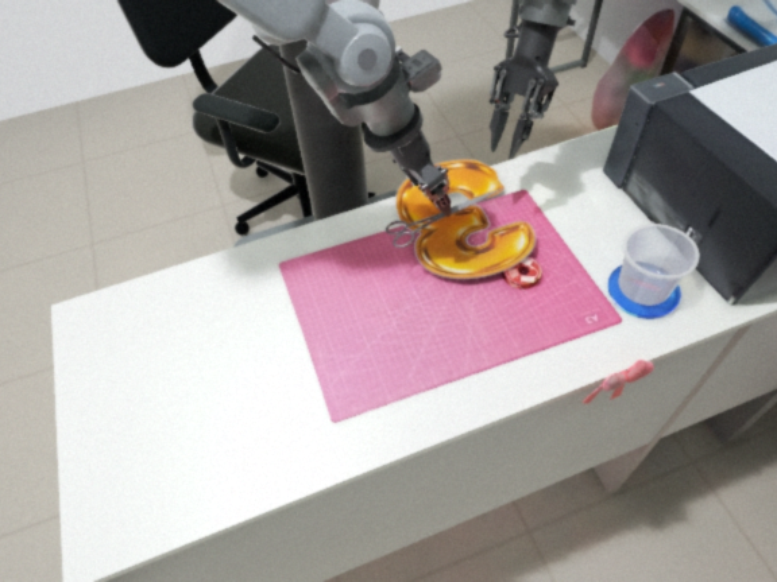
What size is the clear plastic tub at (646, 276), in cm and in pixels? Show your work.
Actual size ≈ 11.9 cm
Edges: (622, 292), (681, 230)
Apparent size = sqrt((681 - 622)^2 + (292 - 230)^2) = 86 px
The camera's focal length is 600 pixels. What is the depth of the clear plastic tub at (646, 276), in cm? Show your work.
Depth = focal length * actual size / apparent size = 600 * 11.9 / 86 = 83.0 cm
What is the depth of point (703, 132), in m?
0.851
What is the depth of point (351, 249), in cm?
99.6
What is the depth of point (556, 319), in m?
0.892
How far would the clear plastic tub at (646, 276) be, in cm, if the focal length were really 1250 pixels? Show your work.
Depth = focal length * actual size / apparent size = 1250 * 11.9 / 86 = 173.0 cm
